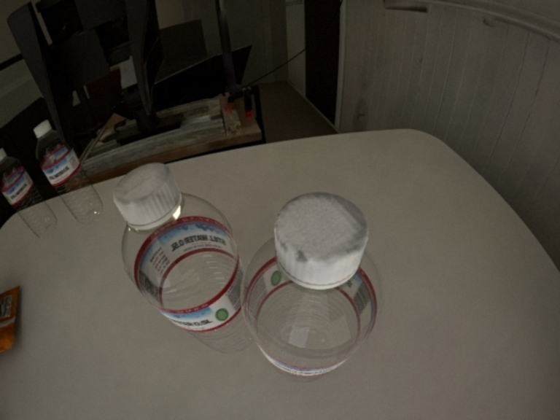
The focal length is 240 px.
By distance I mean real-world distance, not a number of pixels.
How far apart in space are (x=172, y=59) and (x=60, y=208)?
43.11 inches

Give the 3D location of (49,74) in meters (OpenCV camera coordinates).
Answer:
(-0.162, -0.096, 0.097)

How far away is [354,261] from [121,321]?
29.4cm

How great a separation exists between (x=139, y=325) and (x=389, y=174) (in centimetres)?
44.1

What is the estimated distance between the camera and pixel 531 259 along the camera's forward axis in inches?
9.52

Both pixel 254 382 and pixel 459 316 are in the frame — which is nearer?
pixel 254 382

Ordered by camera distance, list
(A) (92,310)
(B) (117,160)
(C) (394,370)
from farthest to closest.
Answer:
(B) (117,160)
(A) (92,310)
(C) (394,370)

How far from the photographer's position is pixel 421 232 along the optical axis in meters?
0.306

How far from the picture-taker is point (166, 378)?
18.8 centimetres

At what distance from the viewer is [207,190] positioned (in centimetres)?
38.9

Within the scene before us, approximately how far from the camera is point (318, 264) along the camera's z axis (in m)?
0.061

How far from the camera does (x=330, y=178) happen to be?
39.6 cm

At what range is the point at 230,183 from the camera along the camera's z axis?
1.307ft

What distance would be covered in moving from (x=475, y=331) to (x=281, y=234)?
29.5 centimetres

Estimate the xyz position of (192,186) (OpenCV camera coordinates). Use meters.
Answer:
(-0.150, -0.041, 0.399)

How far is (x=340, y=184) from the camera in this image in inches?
15.13

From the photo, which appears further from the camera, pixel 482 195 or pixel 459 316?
pixel 482 195
